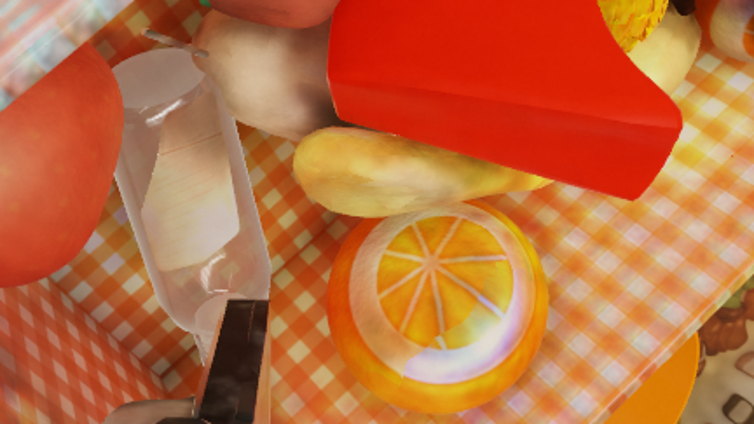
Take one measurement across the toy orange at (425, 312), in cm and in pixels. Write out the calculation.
Real span ~ 5.4 cm
Edge pixels: (329, 330), (547, 290)
Span in the image = sqrt((547 - 329)**2 + (330 - 290)**2) = 222 px
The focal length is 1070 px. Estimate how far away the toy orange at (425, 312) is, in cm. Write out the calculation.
Distance = focal length * real span / span in the image = 1070 * 5.4 / 222 = 26.0 cm
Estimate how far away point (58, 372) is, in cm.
24.2
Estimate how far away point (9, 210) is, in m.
0.20
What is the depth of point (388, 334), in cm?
24.8
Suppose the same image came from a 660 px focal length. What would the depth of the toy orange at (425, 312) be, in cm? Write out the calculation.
Distance = focal length * real span / span in the image = 660 * 5.4 / 222 = 16.1 cm
